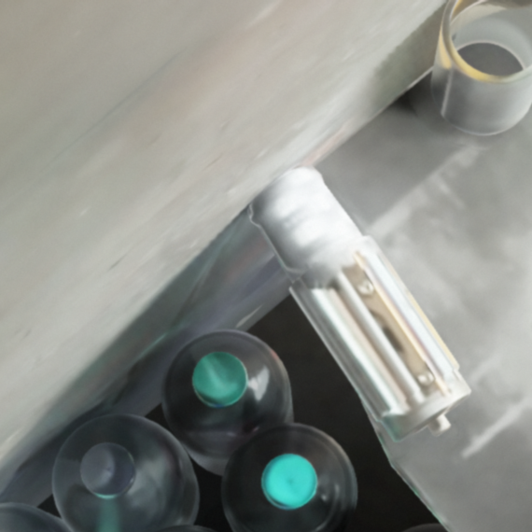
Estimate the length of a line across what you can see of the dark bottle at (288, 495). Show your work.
True span ≈ 7.8 cm
Opposite edges: (230, 525), (351, 464)
Span in the image = √((351 - 230)² + (525 - 464)²) = 136 px
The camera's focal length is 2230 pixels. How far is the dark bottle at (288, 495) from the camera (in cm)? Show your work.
Depth = focal length × true span / span in the image = 2230 × 7.8 / 136 = 127.9 cm
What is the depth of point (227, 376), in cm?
122.3
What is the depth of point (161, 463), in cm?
127.9
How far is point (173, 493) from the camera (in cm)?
129.0
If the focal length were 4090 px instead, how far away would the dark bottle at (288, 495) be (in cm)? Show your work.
Depth = focal length × true span / span in the image = 4090 × 7.8 / 136 = 234.6 cm
